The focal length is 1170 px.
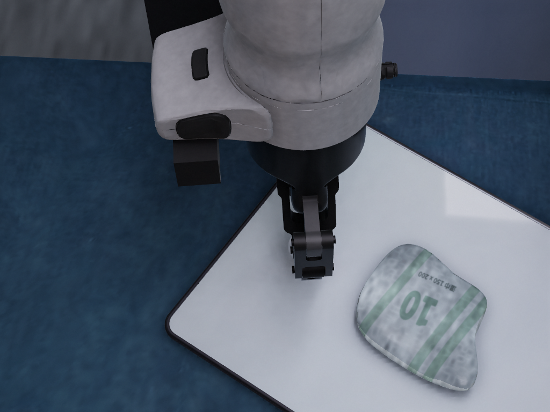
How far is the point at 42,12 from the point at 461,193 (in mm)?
1243

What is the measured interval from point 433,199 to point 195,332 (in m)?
0.204

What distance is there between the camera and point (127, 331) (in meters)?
0.826

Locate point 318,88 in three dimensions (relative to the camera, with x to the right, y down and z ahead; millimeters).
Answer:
(23, -62, 616)

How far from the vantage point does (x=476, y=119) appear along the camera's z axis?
0.912 meters

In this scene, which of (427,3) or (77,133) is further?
(427,3)

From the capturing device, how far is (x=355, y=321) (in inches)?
32.31

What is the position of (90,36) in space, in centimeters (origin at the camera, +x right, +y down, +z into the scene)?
(-30.3, -27.8, 192.3)

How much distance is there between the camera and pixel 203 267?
851mm

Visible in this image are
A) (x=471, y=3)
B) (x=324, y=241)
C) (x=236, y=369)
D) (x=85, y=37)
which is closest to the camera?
(x=324, y=241)

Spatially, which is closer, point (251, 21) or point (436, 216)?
point (251, 21)

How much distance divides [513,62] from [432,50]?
0.250 ft

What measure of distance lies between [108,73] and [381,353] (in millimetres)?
326

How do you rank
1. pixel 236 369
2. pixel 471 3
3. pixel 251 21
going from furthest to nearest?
pixel 471 3 > pixel 236 369 > pixel 251 21

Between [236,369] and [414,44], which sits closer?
[236,369]

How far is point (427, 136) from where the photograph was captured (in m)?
0.905

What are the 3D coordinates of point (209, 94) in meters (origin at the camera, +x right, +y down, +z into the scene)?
(-0.036, -0.061, 0.647)

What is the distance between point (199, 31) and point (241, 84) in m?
0.056

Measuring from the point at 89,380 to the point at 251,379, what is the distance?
0.112 metres

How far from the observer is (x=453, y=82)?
36.68 inches

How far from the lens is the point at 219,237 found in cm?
86.3

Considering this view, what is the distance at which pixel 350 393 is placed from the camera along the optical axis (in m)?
0.793

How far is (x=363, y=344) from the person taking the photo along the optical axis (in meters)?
0.811
